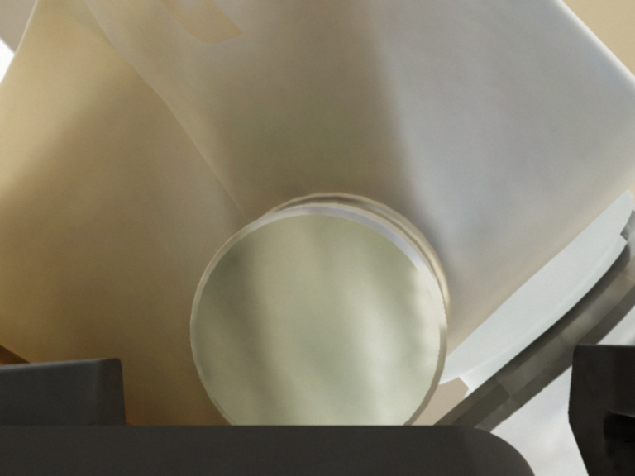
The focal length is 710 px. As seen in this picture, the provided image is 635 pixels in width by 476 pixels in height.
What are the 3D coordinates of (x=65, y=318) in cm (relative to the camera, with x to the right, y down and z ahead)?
(-5.9, 1.9, 16.8)

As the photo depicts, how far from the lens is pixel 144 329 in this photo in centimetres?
16.7

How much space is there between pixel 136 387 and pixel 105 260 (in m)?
0.031

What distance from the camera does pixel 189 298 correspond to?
16.6 centimetres

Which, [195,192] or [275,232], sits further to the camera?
[195,192]

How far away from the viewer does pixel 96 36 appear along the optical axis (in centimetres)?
16.7

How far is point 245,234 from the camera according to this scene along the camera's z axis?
13.5 cm

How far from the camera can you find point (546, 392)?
0.168 metres

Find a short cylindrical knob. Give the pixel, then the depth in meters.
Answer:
(377, 303), 0.132 meters

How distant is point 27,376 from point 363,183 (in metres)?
0.090

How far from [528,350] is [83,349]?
103mm

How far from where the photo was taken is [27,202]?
169 millimetres

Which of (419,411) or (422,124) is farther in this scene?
(422,124)

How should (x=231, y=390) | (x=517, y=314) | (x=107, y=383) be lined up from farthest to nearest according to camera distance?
(x=517, y=314)
(x=231, y=390)
(x=107, y=383)

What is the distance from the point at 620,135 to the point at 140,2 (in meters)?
0.111

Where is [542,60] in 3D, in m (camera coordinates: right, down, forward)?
(0.049, -0.039, 0.155)

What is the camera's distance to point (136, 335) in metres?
0.167

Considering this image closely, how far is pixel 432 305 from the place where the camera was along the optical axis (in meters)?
0.131
